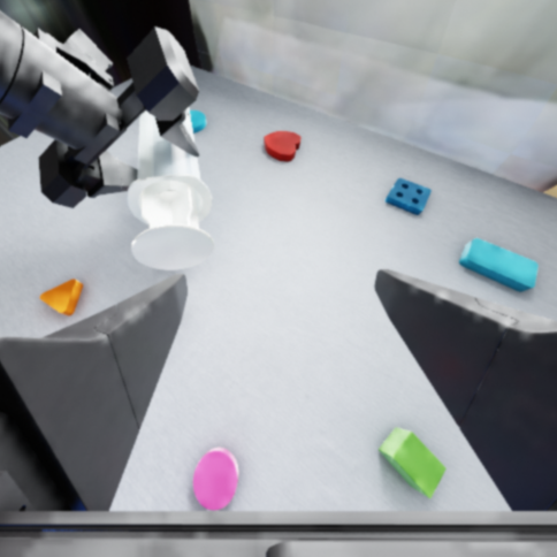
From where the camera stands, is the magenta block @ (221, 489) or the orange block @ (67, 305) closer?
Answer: The magenta block, it seems.
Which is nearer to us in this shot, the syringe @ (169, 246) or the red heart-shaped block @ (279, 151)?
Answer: The syringe is nearer the lens.
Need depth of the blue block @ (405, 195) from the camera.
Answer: 0.340 m.
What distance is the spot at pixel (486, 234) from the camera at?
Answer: The camera is 0.338 m from the spot at pixel (486, 234).
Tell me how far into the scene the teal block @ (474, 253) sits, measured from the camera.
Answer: Around 0.307 m.
